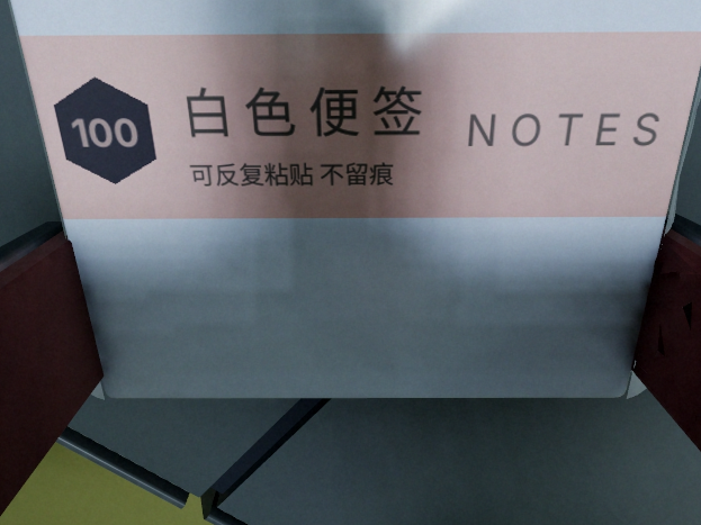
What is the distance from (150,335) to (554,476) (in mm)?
184

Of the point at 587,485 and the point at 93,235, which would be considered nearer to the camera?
the point at 93,235

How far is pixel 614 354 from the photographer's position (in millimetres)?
74

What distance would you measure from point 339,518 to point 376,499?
0.059 feet

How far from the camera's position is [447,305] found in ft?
0.234

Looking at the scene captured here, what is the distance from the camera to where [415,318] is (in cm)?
7.2

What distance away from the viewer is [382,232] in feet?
0.221

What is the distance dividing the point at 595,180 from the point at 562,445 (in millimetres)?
163

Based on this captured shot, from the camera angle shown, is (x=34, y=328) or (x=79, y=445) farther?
(x=79, y=445)

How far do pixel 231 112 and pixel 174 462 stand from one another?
0.565 feet

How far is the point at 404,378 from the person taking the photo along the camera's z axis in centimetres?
7.6

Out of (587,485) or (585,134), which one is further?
(587,485)

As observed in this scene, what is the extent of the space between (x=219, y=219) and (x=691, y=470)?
221 mm

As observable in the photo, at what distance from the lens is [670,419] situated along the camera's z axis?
0.192 m

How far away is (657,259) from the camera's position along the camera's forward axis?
68 mm

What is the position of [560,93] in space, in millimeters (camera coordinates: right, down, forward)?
(24, -20, 60)

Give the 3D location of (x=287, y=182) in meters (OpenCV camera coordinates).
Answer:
(-0.008, -0.010, 0.065)

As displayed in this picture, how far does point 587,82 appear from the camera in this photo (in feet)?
0.195

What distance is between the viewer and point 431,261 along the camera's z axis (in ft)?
0.226

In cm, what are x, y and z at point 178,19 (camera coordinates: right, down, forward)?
(-1.9, -2.7, 5.8)
